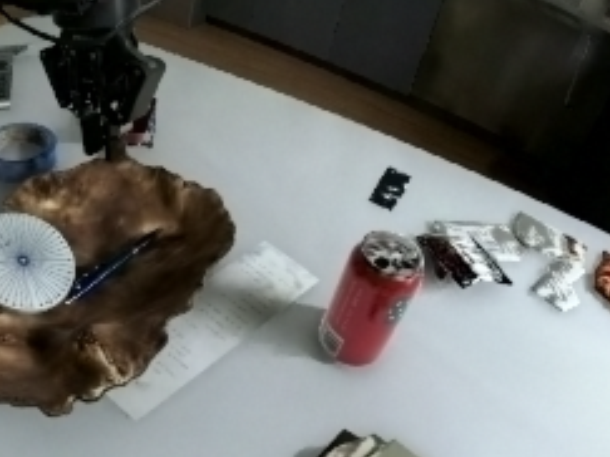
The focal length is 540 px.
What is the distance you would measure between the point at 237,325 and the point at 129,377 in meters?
0.146

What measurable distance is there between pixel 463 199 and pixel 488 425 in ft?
1.264

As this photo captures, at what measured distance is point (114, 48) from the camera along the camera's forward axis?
0.403 m

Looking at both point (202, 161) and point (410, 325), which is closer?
point (410, 325)

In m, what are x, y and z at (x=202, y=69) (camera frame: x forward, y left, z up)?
(0.898, 0.178, 0.273)

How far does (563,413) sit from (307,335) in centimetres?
28.5

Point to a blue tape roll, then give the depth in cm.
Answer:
(48, 141), 60.1 cm

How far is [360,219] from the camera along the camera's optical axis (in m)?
0.677

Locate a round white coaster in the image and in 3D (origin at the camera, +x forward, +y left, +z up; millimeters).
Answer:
(11, 277), at (424, 254, -43)

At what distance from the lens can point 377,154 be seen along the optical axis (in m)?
0.816

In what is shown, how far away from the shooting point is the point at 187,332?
1.567 ft

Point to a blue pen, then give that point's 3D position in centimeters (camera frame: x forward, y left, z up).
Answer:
[96, 279], at (47.0, 19.0, -4.7)

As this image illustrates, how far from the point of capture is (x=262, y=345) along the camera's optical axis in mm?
492

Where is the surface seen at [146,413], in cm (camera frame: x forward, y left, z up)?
(40.6, 12.7, -14.7)

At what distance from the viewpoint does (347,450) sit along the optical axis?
41.1 cm

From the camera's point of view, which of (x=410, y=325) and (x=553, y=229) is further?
(x=553, y=229)

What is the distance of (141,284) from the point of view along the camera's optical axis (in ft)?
1.598

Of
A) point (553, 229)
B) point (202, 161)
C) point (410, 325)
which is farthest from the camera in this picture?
point (553, 229)

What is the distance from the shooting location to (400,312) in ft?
1.475

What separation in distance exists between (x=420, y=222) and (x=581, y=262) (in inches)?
10.32

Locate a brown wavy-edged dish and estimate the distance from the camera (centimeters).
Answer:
(28, 357), 38.5 centimeters
